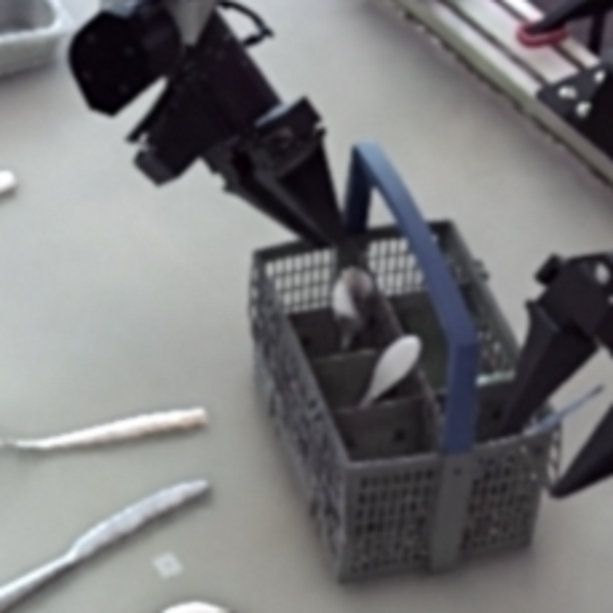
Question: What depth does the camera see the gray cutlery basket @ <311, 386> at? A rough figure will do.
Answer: About 1.5 metres.

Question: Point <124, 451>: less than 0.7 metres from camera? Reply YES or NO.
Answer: NO.

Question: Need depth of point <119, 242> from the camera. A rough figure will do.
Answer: About 1.8 metres.

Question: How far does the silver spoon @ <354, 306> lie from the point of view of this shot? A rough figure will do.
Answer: About 1.6 metres.

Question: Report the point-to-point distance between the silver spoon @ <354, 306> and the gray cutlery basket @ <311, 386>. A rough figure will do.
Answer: About 0.1 metres.

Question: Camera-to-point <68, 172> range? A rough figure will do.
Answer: About 1.9 metres.

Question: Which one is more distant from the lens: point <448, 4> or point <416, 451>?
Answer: Point <448, 4>.

